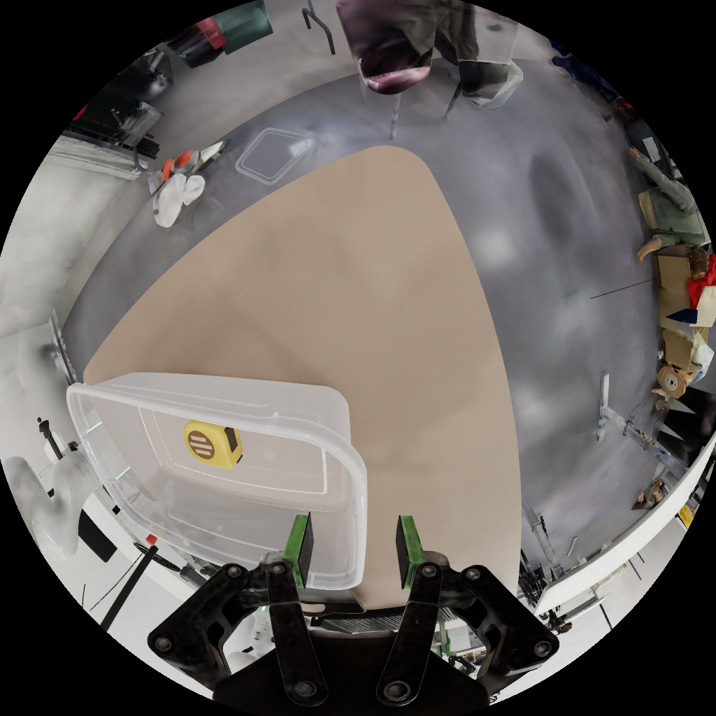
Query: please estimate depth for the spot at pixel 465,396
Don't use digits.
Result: twenty-three centimetres
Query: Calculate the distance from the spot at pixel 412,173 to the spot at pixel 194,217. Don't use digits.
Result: one hundred thirty-three centimetres
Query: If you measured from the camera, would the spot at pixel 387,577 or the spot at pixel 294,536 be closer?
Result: the spot at pixel 294,536
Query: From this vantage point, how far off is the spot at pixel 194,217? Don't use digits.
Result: ninety-nine centimetres
